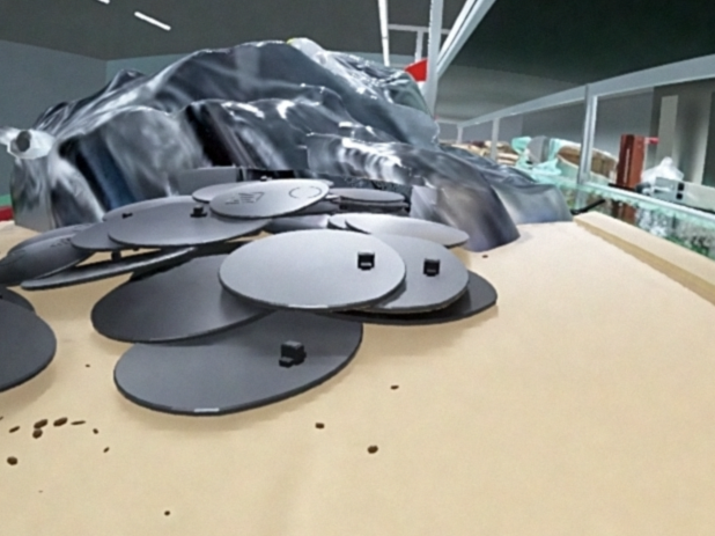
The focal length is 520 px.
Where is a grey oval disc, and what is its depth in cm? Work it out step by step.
Pixel: (296, 199)
Opposite edges: (209, 206), (329, 193)
Span in pixels = √((329 - 209)² + (206 - 193)²) = 121 px
Real span ≈ 5.5 cm
Depth = focal length · real span / span in pixels = 520 · 5.5 / 121 = 23.6 cm
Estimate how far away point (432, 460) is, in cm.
8.8
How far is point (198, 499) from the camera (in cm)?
7.5
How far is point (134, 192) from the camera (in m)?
0.287
